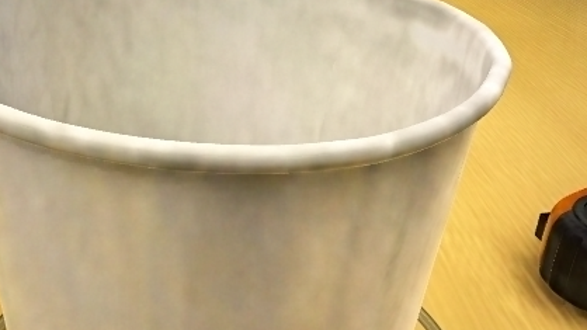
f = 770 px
Q: How far away from the viewer does the surface at (468,208) sit?
A: roughly 423 millimeters
Q: Check: the white paper cup @ (231,277) nearer than 130 millimeters to camera? Write 1 for yes and 0 for no.
A: 1
Q: Distance between the white paper cup @ (231,277) and the surface at (304,329) please
A: roughly 13 millimeters
Q: How far do you reckon the surface at (243,166) is from the surface at (468,208)?
A: roughly 365 millimeters
Q: Camera distance of the surface at (311,13)?
A: roughly 154 millimeters
Q: Estimate the distance between the camera and the surface at (304,329).
A: roughly 92 millimeters
Q: quick q: the surface at (544,59) under 2000 millimeters from the cam? Write 1 for yes and 0 for no.
A: 1
Q: Of the surface at (243,166) and the surface at (586,37), is the latter farther from the camera? Write 1 for yes and 0 for no.
A: 1
